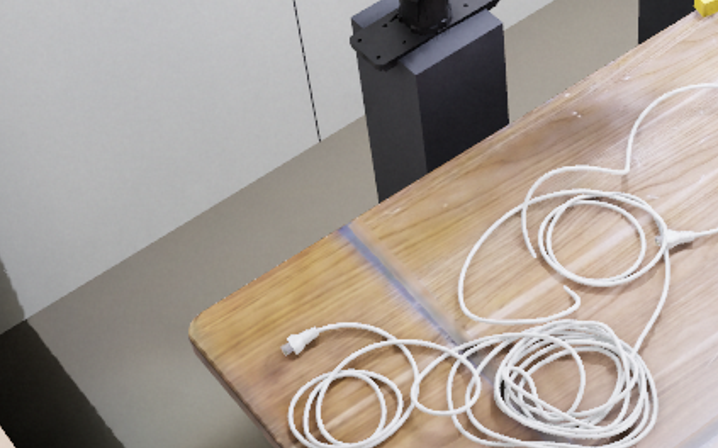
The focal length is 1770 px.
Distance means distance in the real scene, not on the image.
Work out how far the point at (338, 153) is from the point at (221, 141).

0.8 ft

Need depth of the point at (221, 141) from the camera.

10.4 ft

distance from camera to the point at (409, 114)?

7.5 ft

